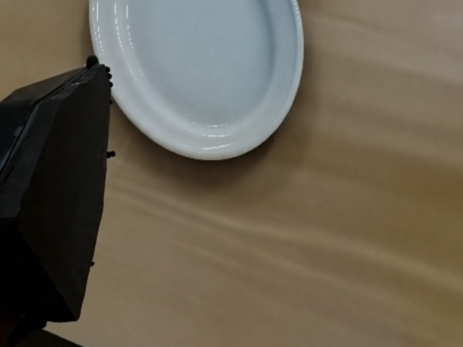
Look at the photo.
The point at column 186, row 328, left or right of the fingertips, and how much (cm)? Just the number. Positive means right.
-4.4
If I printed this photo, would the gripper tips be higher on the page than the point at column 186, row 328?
yes
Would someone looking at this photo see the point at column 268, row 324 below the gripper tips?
yes
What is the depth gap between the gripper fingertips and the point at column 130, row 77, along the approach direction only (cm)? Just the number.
14.3
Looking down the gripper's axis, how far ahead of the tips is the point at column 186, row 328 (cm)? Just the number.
2.7
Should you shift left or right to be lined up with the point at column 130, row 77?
left
